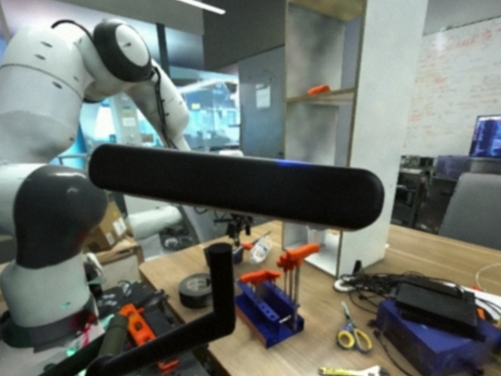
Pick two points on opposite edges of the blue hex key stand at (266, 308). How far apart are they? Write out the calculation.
Actual size ~ 13.2 cm
Opposite edges: (246, 325), (284, 294)
Size in pixels = sqrt((284 - 246)**2 + (325 - 294)**2) = 49 px
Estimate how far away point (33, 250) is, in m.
0.364
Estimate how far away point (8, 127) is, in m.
0.372
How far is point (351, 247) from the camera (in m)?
0.891
